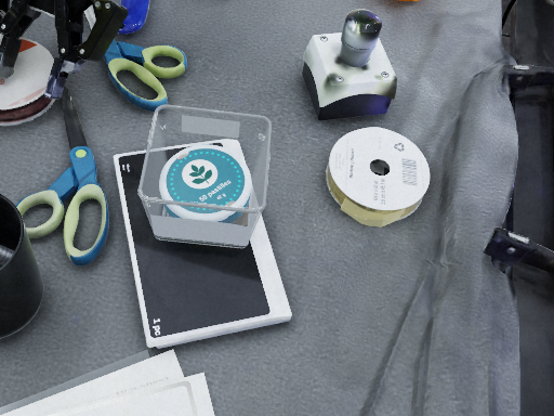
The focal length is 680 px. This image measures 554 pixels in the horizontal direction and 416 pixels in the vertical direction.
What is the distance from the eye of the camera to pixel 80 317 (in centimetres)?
56.0

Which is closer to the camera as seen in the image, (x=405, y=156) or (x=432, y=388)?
(x=432, y=388)

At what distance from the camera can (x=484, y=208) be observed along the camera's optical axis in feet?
2.121

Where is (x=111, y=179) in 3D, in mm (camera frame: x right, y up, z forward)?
(-156, 27, 640)

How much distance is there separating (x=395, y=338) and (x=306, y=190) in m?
0.169

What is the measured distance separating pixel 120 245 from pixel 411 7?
468mm

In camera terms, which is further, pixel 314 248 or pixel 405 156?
pixel 405 156

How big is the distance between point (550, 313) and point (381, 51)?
0.998ft

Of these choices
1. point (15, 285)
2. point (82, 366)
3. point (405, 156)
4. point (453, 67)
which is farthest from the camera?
point (453, 67)

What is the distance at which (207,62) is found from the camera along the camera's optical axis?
73.8 cm

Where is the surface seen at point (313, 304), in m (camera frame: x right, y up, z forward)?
(0.032, -0.085, 0.592)

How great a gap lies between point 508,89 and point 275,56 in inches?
10.17

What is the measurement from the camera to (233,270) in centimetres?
58.0

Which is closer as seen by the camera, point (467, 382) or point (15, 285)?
point (15, 285)

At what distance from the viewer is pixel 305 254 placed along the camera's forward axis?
24.40 inches

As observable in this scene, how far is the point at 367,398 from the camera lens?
549 mm

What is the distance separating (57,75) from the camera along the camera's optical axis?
631 mm

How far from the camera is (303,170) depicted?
0.672 metres

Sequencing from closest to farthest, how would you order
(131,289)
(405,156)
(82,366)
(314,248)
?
(82,366), (131,289), (314,248), (405,156)

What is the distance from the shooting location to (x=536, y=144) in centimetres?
72.3

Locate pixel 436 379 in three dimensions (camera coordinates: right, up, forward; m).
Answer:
(0.130, -0.140, 0.551)

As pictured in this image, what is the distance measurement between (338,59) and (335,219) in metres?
0.166

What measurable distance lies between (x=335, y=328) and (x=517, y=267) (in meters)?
0.189
